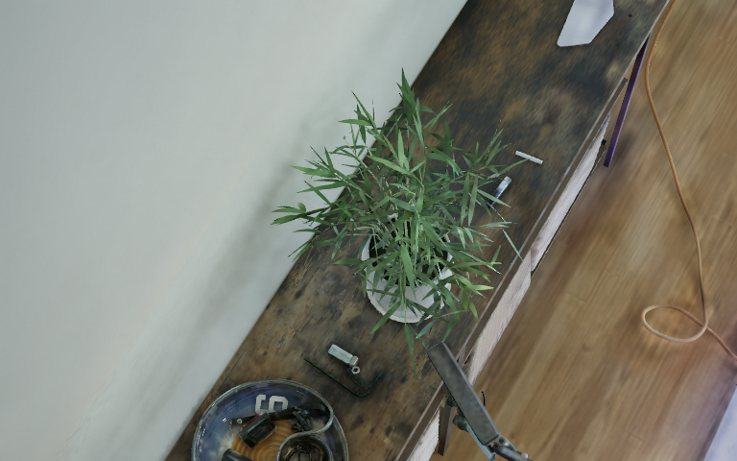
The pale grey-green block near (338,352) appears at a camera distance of 2.57 m.
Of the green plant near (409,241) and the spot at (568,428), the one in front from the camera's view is the green plant near (409,241).
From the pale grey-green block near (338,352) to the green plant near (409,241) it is 0.39 m.
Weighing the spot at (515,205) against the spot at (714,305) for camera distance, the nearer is the spot at (515,205).
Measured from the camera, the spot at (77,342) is 1.86 m away.
